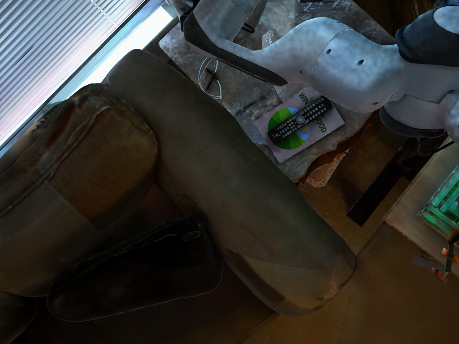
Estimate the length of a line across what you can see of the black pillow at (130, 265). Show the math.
Actual span ≈ 19.5 cm
Opposite edges: (125, 240), (141, 308)
Span in pixels = sqrt((141 - 125)^2 + (308 - 240)^2) = 70 px
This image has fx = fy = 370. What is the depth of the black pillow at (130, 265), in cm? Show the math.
Depth = focal length * actual span / span in pixels = 370 * 19.5 / 70 = 103.1 cm
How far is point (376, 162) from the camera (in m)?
1.613
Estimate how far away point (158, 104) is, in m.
1.050
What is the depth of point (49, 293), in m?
1.003
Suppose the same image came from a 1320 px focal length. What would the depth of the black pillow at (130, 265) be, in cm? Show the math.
Depth = focal length * actual span / span in pixels = 1320 * 19.5 / 70 = 367.7 cm
